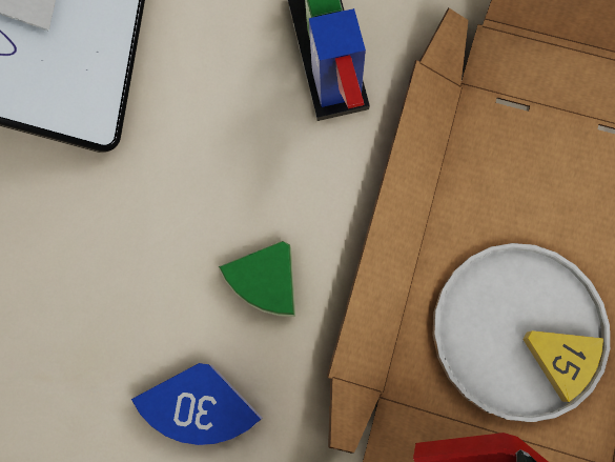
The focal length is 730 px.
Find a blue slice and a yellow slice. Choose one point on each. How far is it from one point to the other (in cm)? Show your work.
Blue slice: pixel (186, 404), depth ≈ 47.5 cm
Yellow slice: pixel (571, 355), depth ≈ 47.3 cm
Offset across the image ≈ 25.1 cm
Depth offset = 47.5 − 47.3 = 0.2 cm
Distance = √(offset across the image² + depth offset²) = √(25.1² + 0.2²) = 25.1 cm
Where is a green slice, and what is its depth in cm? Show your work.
Location: (248, 275)
Opposite edges: (227, 282), (293, 278)
Apparent span = √((293 − 227)² + (282 − 278)²) = 66 px
Actual span ≈ 4.5 cm
Distance = focal length × actual span ÷ apparent span = 730 × 4.5 ÷ 66 = 49.8 cm
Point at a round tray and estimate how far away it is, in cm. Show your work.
Location: (533, 279)
Opposite edges: (433, 332), (609, 332)
Apparent span = 609 − 433 = 176 px
Actual span ≈ 11.7 cm
Distance = focal length × actual span ÷ apparent span = 730 × 11.7 ÷ 176 = 48.5 cm
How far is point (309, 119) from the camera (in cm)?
54.3
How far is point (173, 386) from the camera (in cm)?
47.8
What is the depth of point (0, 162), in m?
0.537
